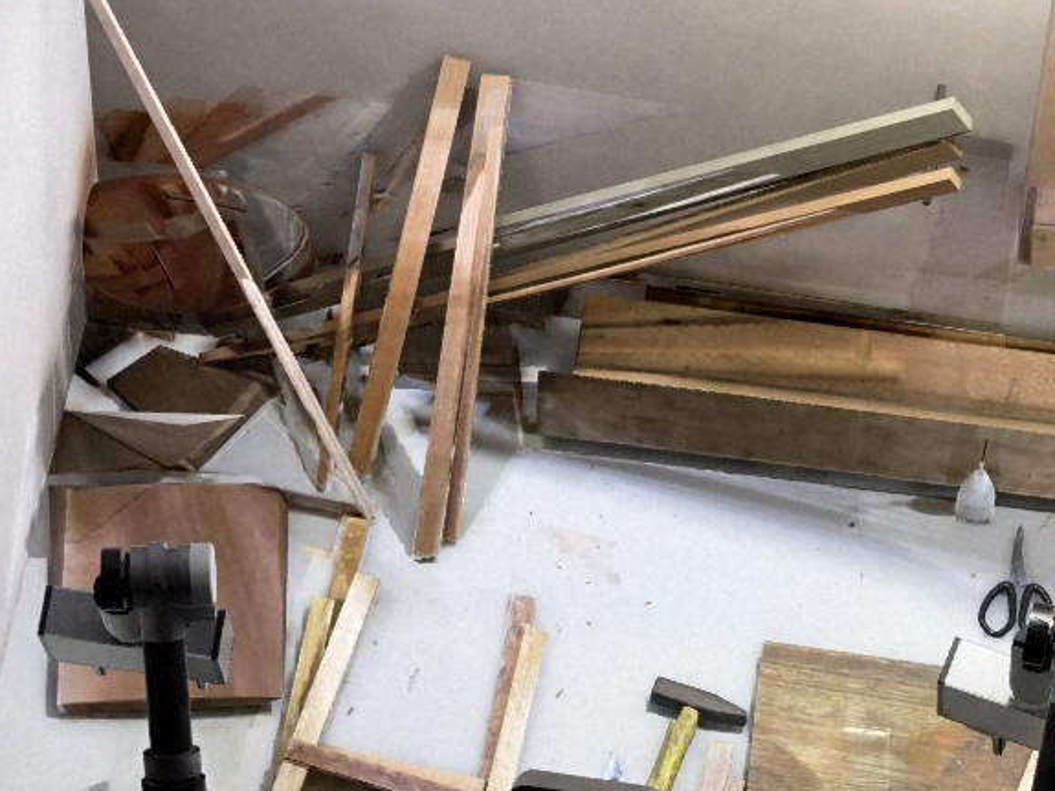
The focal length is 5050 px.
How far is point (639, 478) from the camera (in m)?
4.602
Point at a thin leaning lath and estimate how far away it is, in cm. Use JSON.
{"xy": [246, 278], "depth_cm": 441.2}
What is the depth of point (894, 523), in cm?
457.0
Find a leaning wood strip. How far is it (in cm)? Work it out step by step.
Pixel: (488, 87)
Edges: (424, 555), (495, 75)
Apparent size = √((495 − 424)² + (555 − 75)²) = 485 px
Real size ≈ 45.0 cm
Depth = focal length × real size ÷ apparent size = 5050 × 45.0 ÷ 485 = 468.6 cm
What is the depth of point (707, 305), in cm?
460.8
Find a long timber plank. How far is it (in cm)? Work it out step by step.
Pixel: (767, 423)
Edges: (792, 465), (800, 403)
Apparent size = √((800 − 792)² + (465 − 403)²) = 63 px
Real size ≈ 5.7 cm
Depth = focal length × real size ÷ apparent size = 5050 × 5.7 ÷ 63 = 456.9 cm
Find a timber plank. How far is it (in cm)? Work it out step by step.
Pixel: (663, 345)
Edges: (813, 403), (823, 325)
Apparent size = √((823 − 813)² + (403 − 325)²) = 79 px
Real size ≈ 7.2 cm
Depth = focal length × real size ÷ apparent size = 5050 × 7.2 ÷ 79 = 460.3 cm
